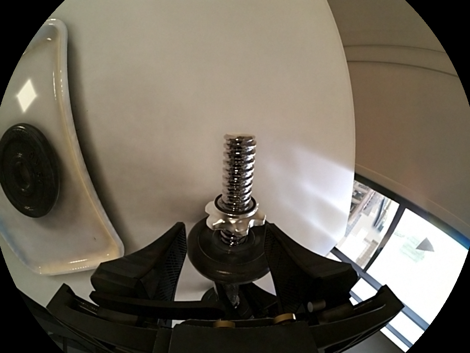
**Verify: TCP axis passes within 42 mm of the silver dumbbell bar at (x=233, y=154).**
no

**Is the spot at (x=250, y=31) left or right of the robot hand?**
right

**Distance, please: fingertips to the spot at (x=225, y=166).**
roughly 50 mm

**In this picture, how far from the camera is the silver nut at (x=216, y=212)?**
roughly 132 mm

